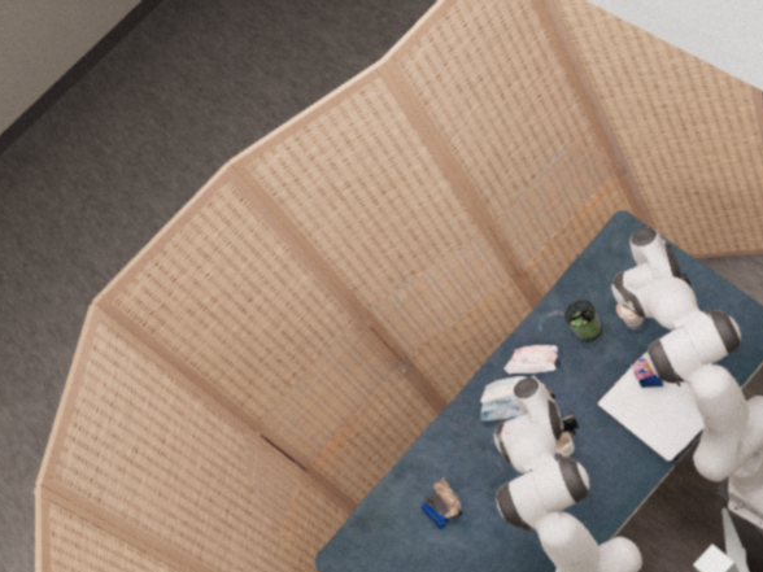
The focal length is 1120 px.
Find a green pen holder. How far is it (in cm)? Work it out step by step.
Location: (589, 333)
Edges: (575, 302), (591, 341)
Size in pixels = sqrt((591 - 575)**2 + (341 - 302)**2) = 42 px
True size ~ 13.1 cm
Depth = focal length * true size / size in pixels = 1120 * 13.1 / 42 = 349.3 cm
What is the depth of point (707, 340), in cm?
255.7
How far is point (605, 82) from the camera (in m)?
3.423
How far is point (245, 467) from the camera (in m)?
3.490
